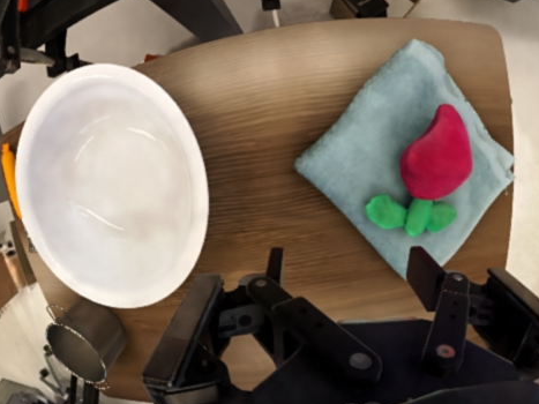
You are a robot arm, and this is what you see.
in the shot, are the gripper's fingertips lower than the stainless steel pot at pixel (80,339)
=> No
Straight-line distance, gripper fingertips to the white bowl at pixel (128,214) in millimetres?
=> 223 mm
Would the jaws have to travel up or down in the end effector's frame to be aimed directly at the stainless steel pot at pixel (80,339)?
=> Down
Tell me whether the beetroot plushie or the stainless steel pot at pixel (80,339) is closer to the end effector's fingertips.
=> The beetroot plushie
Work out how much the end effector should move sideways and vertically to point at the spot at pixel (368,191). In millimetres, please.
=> 31 mm to the right, then 22 mm up
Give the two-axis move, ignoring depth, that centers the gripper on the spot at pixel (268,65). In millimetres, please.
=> 54 mm to the left, then 129 mm up
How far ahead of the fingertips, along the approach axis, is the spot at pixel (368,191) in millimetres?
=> 77 mm
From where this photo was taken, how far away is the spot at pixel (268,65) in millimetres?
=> 230 mm
